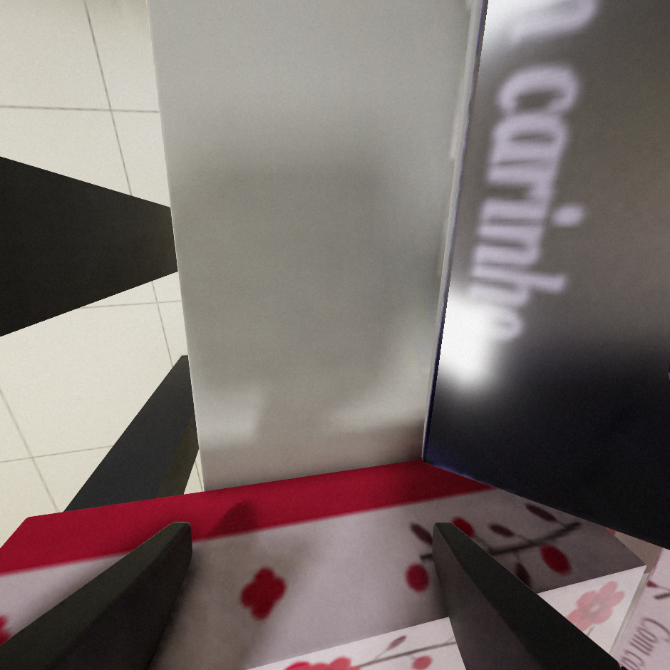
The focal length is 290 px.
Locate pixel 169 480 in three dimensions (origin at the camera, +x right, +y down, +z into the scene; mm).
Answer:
(-352, 309, 605)

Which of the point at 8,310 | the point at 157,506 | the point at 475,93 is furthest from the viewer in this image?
the point at 8,310

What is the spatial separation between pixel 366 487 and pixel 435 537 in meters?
0.029

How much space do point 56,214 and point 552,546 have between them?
0.441m

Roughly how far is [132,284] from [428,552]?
1.723ft

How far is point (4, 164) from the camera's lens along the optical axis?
0.751 ft

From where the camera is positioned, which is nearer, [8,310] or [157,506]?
[157,506]

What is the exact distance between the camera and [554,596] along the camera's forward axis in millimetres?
71

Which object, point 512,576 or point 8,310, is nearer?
point 512,576

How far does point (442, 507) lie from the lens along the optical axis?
0.296 ft

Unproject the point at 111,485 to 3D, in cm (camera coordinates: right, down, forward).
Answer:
(-42.9, 28.9, 54.2)

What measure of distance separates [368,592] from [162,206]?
699 millimetres

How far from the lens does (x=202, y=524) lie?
0.271ft

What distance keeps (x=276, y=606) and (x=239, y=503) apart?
3.0 cm

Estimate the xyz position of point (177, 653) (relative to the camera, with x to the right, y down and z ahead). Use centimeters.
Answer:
(-3.2, 6.4, 5.8)

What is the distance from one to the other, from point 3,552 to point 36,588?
0.061 feet

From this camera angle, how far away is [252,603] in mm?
66

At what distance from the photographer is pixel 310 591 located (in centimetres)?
6.8

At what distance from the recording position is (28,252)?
0.829 ft

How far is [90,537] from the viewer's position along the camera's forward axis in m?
0.078

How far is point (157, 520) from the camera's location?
0.274ft

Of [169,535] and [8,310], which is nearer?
[169,535]

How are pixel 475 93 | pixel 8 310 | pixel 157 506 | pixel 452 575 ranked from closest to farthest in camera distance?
1. pixel 475 93
2. pixel 452 575
3. pixel 157 506
4. pixel 8 310
